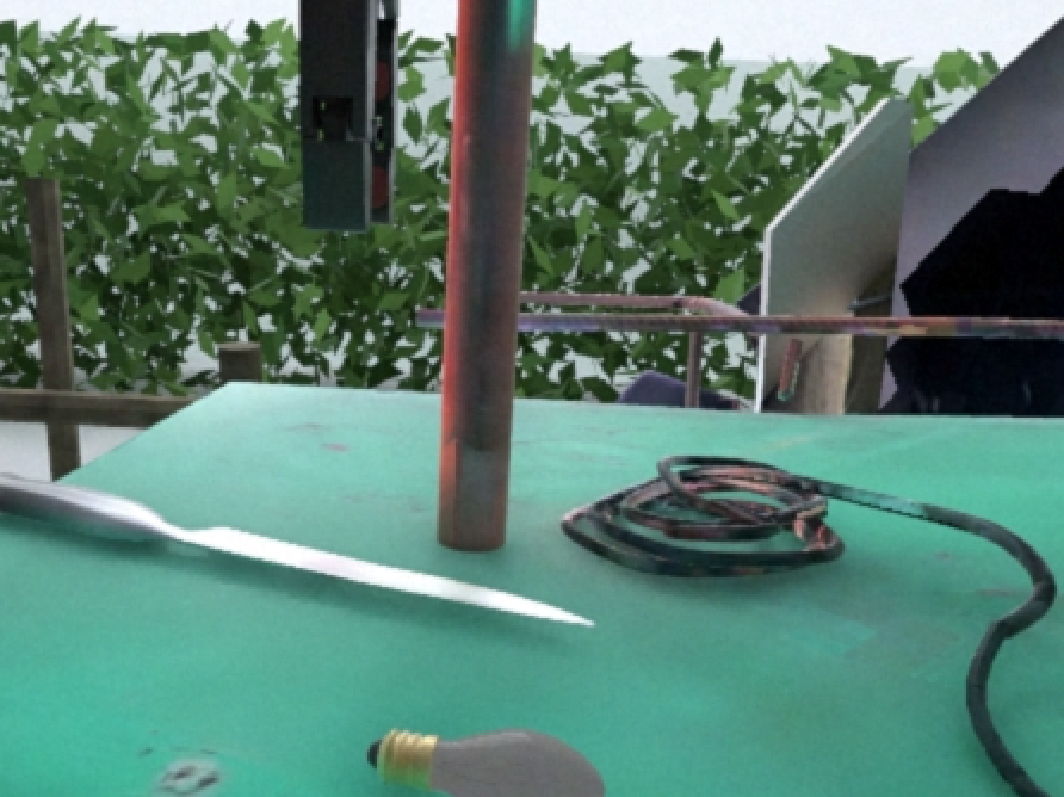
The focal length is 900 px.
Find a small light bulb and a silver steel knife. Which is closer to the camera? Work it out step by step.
Small light bulb: at (518, 764), depth ≈ 18.5 cm
Silver steel knife: at (82, 514), depth ≈ 33.7 cm
Comparison: 18.5 < 33.7
Closer: small light bulb
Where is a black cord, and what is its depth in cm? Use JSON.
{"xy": [1027, 791], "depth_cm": 20.8}
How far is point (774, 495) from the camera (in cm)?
39.7
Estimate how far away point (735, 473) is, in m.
0.391
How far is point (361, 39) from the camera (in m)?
0.522
